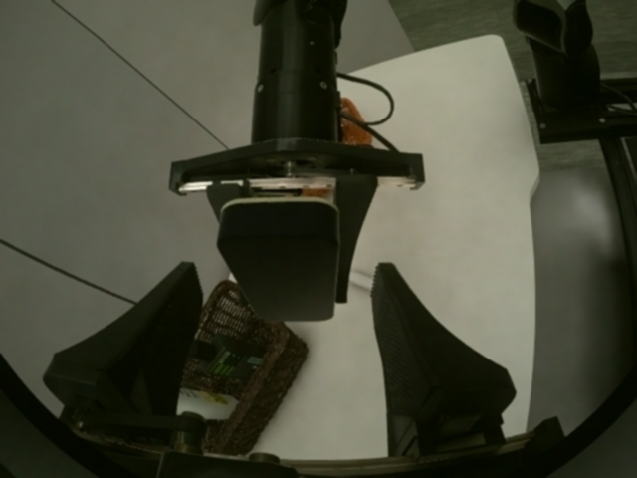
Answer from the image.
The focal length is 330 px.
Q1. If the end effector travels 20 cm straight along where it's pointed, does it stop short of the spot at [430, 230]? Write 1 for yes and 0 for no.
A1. 1

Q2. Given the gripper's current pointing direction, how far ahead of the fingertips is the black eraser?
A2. 0.5 cm

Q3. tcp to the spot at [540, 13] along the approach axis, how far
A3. 26.3 cm

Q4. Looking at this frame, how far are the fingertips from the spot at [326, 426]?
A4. 39.0 cm

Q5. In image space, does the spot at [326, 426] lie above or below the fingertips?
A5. below

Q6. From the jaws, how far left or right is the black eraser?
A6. left by 1.1 cm

